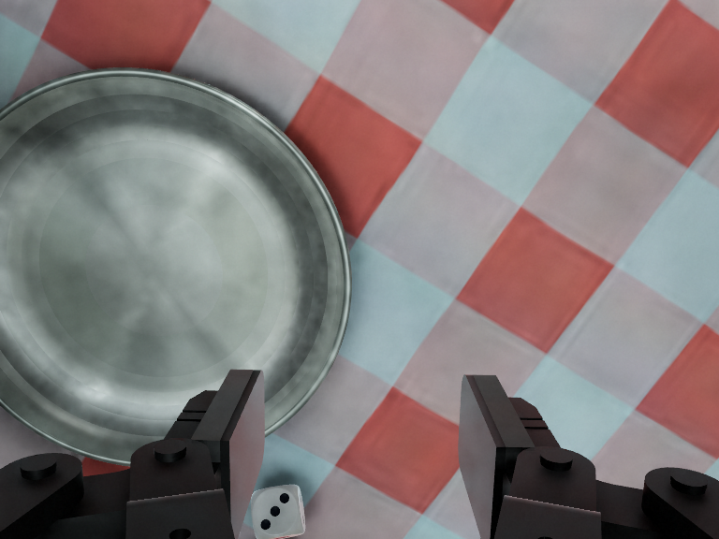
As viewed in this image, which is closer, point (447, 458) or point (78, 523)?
point (78, 523)

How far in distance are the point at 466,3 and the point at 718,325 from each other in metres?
0.145

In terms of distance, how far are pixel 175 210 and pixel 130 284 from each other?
3.2cm

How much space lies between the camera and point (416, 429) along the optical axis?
0.266 m

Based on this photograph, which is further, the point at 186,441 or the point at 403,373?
the point at 403,373

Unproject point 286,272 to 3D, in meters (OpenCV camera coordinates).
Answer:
(-0.025, 0.001, 0.247)

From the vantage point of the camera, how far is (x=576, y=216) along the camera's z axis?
24.4 centimetres

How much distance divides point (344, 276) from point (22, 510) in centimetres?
14.7

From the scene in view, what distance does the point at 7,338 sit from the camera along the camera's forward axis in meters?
0.250

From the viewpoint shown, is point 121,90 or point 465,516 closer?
point 121,90

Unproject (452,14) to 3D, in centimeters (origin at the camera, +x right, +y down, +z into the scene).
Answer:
(3.0, -8.2, 22.6)

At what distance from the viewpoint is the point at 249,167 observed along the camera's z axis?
0.236 m

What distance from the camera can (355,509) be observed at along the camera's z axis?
276mm

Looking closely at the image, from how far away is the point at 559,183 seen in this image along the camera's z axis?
0.789 feet

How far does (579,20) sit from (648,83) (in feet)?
0.103

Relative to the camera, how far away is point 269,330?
0.829 feet

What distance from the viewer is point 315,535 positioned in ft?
0.917
